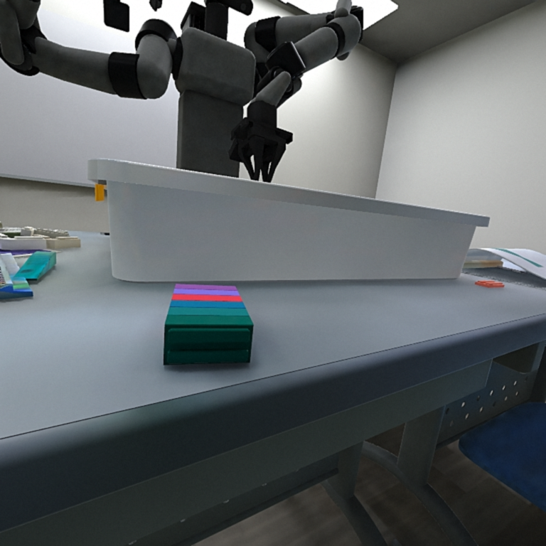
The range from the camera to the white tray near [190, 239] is 0.216 m.
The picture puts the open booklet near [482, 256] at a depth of 0.532 m.
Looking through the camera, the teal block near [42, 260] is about 0.213 m away.
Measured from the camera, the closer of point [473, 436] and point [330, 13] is point [473, 436].
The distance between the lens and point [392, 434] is 0.998 m.
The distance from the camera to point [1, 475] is 0.066 m.
